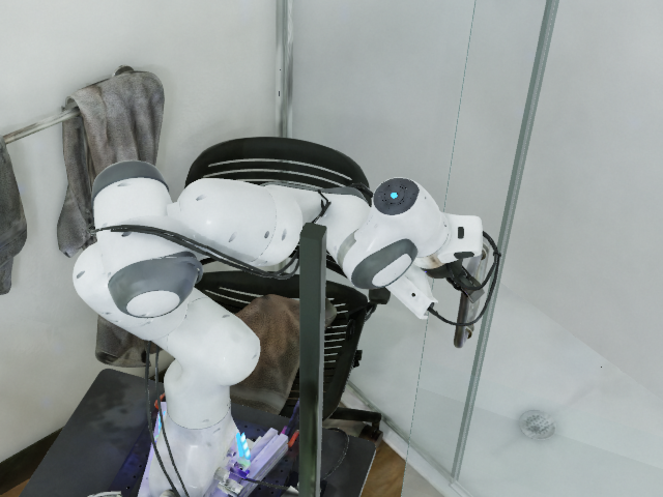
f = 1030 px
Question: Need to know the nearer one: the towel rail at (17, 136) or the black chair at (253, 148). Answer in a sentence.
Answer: The towel rail is nearer.

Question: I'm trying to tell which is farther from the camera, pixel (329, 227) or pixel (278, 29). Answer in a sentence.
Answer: My answer is pixel (278, 29).

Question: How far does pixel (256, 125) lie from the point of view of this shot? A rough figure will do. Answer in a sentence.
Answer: I'd estimate 2.6 meters.

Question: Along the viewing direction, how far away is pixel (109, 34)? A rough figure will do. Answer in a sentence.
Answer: I'd say 2.2 meters.

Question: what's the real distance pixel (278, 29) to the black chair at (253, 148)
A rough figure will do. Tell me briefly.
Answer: Straight line: 0.3 meters.

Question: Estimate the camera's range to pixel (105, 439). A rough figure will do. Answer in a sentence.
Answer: I'd say 2.0 meters.

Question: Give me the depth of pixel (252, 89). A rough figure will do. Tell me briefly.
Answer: Depth: 2.6 meters.

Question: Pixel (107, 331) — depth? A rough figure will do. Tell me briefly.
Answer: 2.5 meters from the camera.

